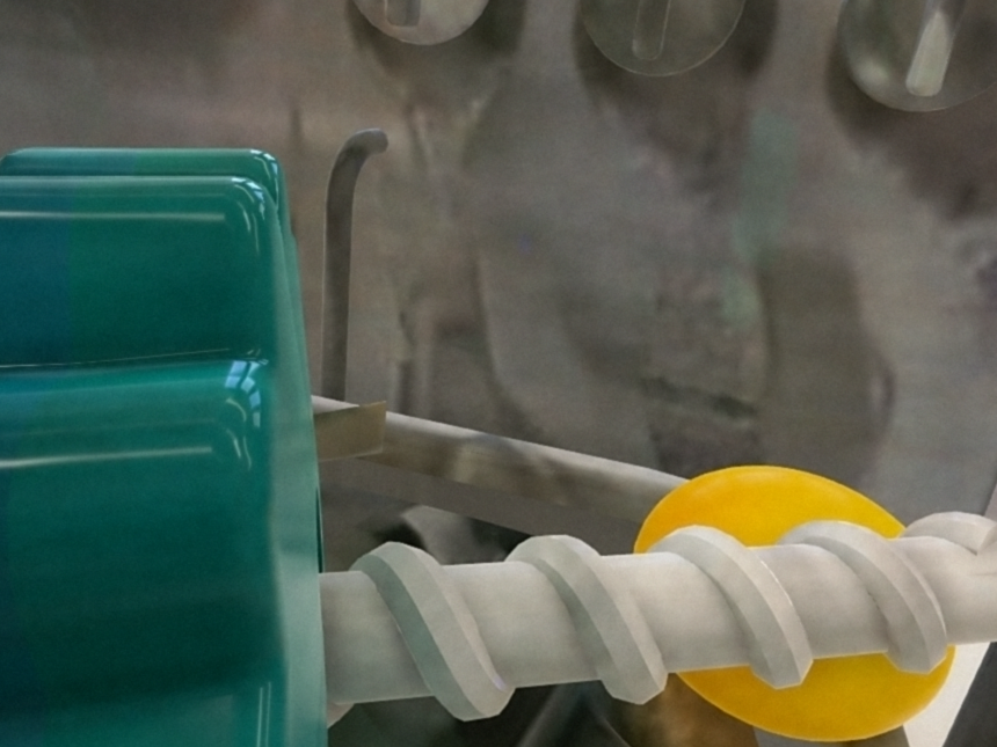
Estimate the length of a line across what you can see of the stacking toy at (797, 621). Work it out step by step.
Real size ≈ 4.8 cm
Opposite edges: (794, 737), (801, 471)
Size in pixels = √((801 − 794)² + (737 − 471)²) = 266 px
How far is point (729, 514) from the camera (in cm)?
14.5
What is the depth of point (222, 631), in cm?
5.2
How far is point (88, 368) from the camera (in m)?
0.060
